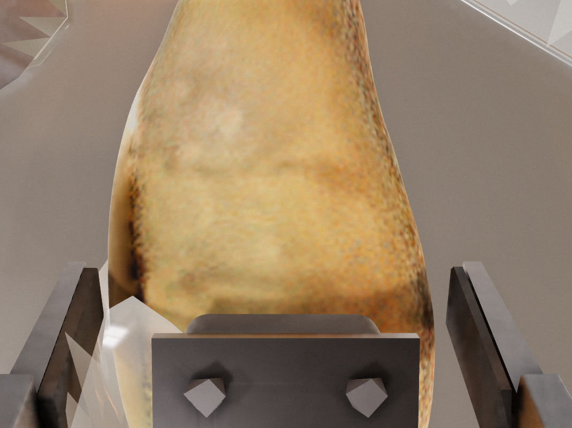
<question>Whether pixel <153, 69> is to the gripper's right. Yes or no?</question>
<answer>No</answer>
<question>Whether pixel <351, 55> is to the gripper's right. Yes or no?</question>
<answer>Yes</answer>
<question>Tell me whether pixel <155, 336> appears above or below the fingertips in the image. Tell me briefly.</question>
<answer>In the image, pixel <155, 336> is below the fingertips.</answer>
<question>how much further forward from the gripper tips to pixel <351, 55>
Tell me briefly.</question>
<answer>Close to 0.018 m.</answer>
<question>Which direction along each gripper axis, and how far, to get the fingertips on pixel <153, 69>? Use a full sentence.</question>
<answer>Move 0.027 m to the left, 0.047 m up and 0.019 m forward.</answer>
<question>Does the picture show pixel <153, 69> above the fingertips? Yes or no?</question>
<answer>Yes.</answer>
